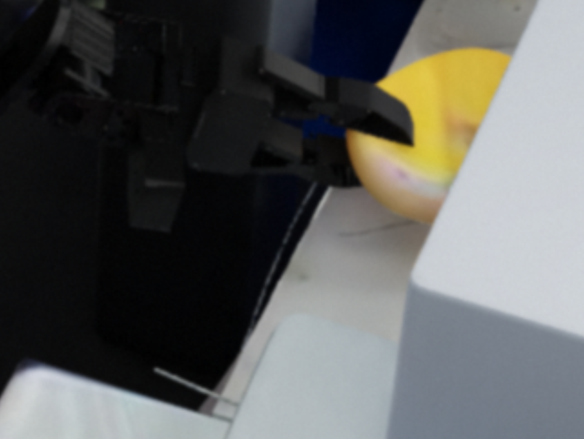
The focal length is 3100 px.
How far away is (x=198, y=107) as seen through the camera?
2.14 m

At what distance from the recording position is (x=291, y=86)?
7.009 feet

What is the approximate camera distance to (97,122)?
6.938ft

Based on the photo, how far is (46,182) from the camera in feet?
9.43

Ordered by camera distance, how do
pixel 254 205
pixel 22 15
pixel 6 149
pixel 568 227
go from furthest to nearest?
pixel 6 149 > pixel 254 205 > pixel 22 15 > pixel 568 227

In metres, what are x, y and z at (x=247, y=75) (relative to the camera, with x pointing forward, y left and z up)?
(2.135, 0.031, 0.099)

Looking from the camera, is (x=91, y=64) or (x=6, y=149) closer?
(x=91, y=64)

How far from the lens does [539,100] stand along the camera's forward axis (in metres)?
1.65

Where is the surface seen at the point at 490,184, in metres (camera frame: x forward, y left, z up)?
(1.606, -0.103, 0.018)

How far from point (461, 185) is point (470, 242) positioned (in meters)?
0.04

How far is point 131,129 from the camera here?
2.11 metres

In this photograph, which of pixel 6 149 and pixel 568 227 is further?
pixel 6 149

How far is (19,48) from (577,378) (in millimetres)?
700

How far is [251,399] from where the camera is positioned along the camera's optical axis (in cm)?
167.3

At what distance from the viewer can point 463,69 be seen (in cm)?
224.9

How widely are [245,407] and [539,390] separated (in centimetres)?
18.1

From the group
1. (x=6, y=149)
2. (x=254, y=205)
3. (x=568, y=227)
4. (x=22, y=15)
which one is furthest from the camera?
(x=6, y=149)

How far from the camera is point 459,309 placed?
1550mm

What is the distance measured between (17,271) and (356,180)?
0.66 metres

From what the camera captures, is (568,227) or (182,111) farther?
(182,111)

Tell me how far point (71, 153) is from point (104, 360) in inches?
10.39

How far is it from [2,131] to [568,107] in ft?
4.38

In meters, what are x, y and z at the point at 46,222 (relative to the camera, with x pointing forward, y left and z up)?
(2.836, 0.225, -0.002)
